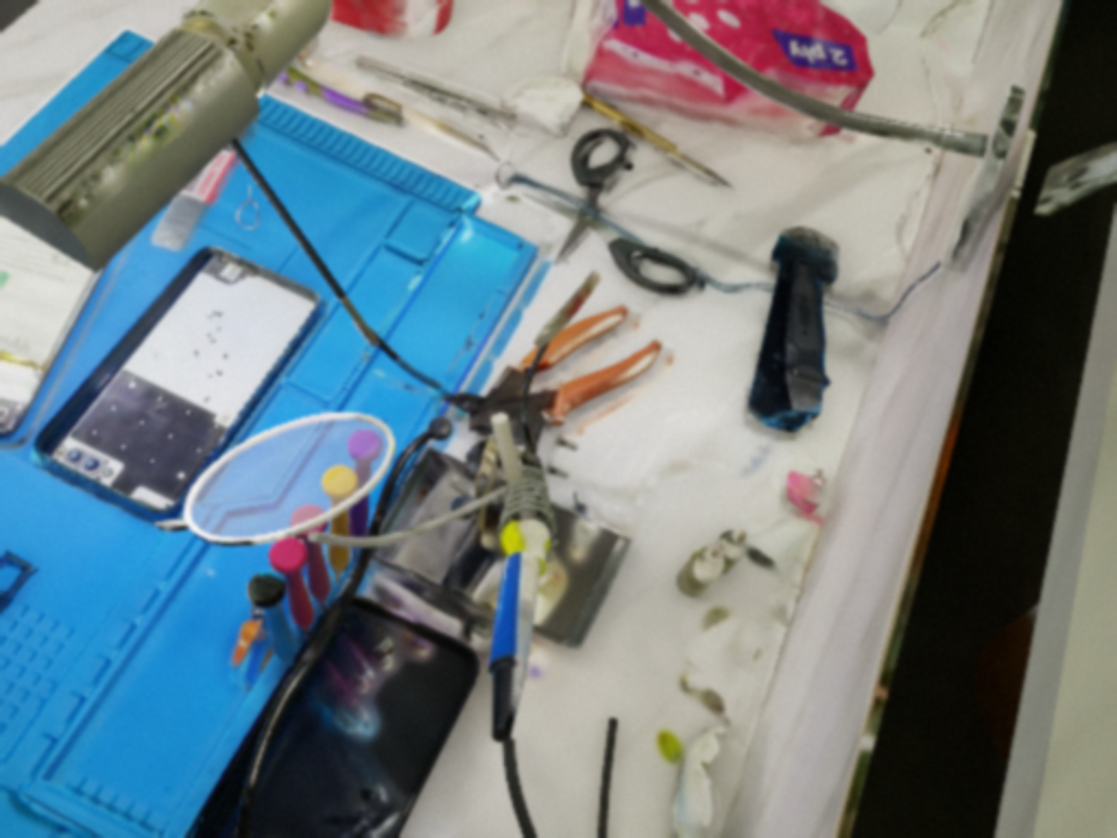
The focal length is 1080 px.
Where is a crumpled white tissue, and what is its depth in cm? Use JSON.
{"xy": [553, 101], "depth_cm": 70.1}
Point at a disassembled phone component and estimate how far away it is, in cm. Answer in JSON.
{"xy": [155, 426], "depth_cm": 55.3}
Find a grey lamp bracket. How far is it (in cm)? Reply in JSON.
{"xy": [995, 147], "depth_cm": 52.7}
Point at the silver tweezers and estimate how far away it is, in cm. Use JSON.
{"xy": [395, 73], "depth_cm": 70.9}
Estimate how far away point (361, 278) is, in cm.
62.6
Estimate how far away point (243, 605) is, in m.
0.52
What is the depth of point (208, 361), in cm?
57.7
